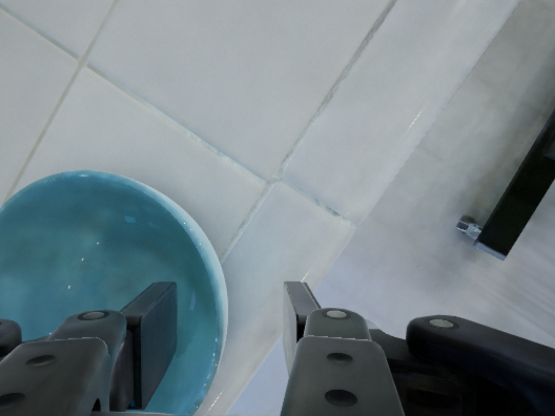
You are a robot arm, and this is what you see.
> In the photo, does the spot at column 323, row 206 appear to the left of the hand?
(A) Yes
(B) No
(B)
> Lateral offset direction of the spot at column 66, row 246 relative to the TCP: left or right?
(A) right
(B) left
(B)
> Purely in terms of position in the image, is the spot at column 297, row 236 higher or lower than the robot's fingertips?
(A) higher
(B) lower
(A)
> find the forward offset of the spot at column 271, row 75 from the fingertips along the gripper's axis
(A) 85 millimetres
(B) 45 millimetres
(B)
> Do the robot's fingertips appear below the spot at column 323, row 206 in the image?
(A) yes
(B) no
(A)
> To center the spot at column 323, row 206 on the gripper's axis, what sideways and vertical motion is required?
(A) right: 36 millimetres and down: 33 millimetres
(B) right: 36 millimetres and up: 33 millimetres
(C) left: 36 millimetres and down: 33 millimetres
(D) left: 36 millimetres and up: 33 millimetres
(B)
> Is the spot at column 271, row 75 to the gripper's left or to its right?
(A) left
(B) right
(B)
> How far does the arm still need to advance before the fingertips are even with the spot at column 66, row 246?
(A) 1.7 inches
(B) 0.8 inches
(A)
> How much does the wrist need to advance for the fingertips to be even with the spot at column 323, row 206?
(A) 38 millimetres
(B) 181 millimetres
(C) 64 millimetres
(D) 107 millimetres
(A)
